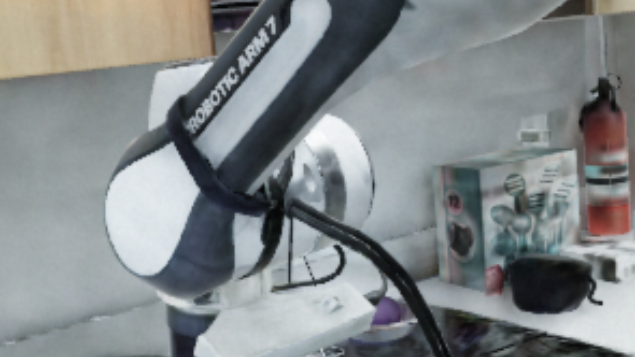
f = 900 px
From where this photo was taken, how far away is the fire extinguisher at (599,117)? Measure in feet.
6.7 feet
does the cardboard box at (528,183) sit further than 8 feet away from the lens
Yes or no?
no
Give me the depth of pixel (629,244). Measure in feet.
5.8 feet
Depth of the black container at (569,284) from the viewer? Measure in feet.
5.0 feet
I need to know which is nearer the camera, pixel (317,89) or pixel (498,153).
pixel (317,89)
Compare the white carton at (618,267) with pixel (625,87): which one is closer to the camera?
the white carton at (618,267)
